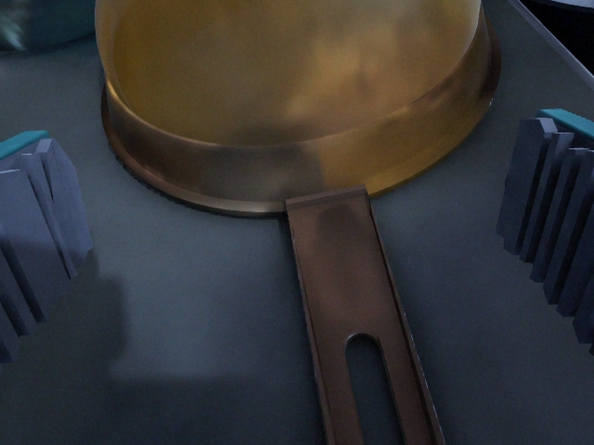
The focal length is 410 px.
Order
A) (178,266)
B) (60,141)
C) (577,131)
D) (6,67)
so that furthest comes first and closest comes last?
(6,67)
(60,141)
(178,266)
(577,131)

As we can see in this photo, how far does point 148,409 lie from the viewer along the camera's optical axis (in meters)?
0.118

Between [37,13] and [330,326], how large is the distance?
0.227 meters

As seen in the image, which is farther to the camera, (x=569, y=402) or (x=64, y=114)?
(x=64, y=114)

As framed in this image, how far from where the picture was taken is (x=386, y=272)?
0.408 feet

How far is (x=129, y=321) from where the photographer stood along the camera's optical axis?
0.134 m

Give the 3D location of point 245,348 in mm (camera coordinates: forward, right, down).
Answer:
(124, -16, 38)

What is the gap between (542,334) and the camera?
115mm

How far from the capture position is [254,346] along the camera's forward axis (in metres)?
0.124

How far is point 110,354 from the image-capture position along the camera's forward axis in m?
0.129

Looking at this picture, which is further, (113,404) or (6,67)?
(6,67)

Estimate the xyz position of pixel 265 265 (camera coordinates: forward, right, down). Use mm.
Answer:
(139, -11, 15)

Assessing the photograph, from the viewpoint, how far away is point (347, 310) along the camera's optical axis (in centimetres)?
11.9

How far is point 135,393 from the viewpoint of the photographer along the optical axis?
0.121 metres

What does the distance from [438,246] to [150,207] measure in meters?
0.107

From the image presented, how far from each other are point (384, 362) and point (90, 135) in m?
0.161

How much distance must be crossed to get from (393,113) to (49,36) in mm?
207
